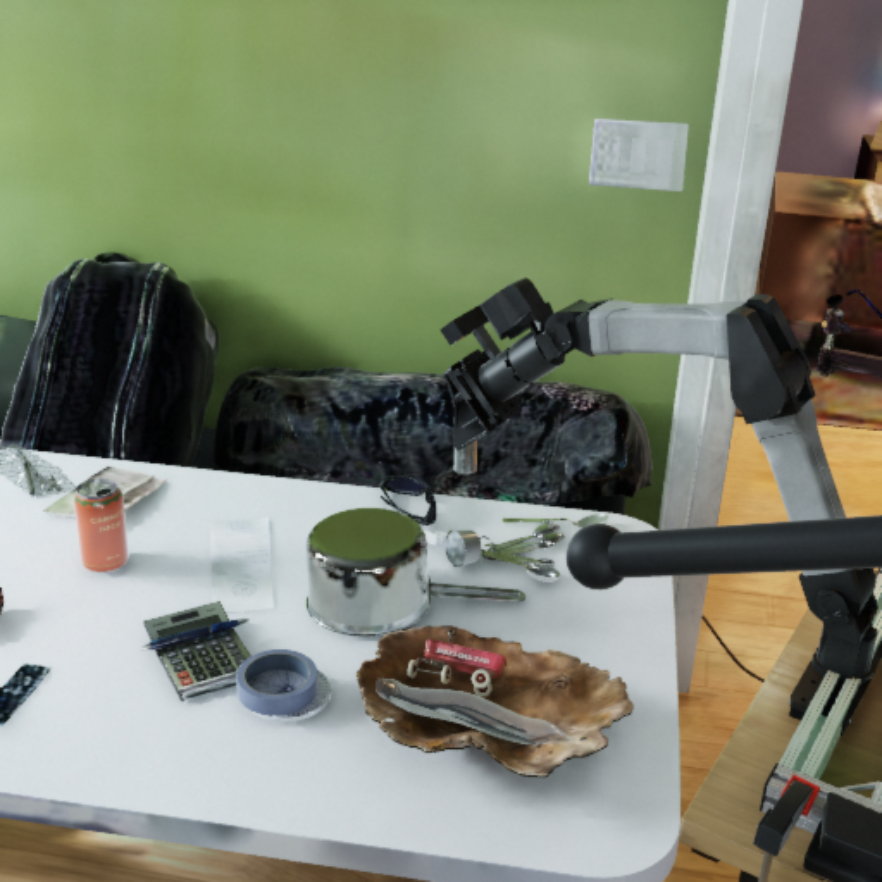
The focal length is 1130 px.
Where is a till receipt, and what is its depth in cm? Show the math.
Pixel: (250, 591)
Edge pixels: (212, 566), (270, 563)
Apparent span = √((270 − 212)² + (566 − 563)²) = 58 px
Physical span ≈ 8.2 cm
Distance from the camera = focal length × physical span ÷ apparent span = 1130 × 8.2 ÷ 58 = 159.8 cm
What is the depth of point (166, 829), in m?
1.188
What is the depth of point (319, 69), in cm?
216.9
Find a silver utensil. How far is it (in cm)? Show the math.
Pixel: (464, 545)
Edge pixels: (452, 530), (452, 564)
Apparent span = 564 − 530 = 34 px
Physical span ≈ 4.9 cm
Distance from the camera = focal length × physical span ÷ apparent span = 1130 × 4.9 ÷ 34 = 162.9 cm
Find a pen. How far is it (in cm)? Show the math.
Pixel: (176, 636)
Edge pixels: (141, 647), (247, 620)
Apparent span = √((247 − 141)² + (647 − 620)²) = 109 px
Physical span ≈ 13.7 cm
Distance from the camera = focal length × physical span ÷ apparent span = 1130 × 13.7 ÷ 109 = 142.0 cm
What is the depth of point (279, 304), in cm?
238.0
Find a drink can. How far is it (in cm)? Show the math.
Pixel: (107, 514)
Edge pixels: (96, 479), (105, 571)
Apparent span = √((105 − 96)² + (571 − 479)²) = 92 px
Physical span ≈ 13.0 cm
Distance from the camera = focal length × physical span ÷ apparent span = 1130 × 13.0 ÷ 92 = 159.7 cm
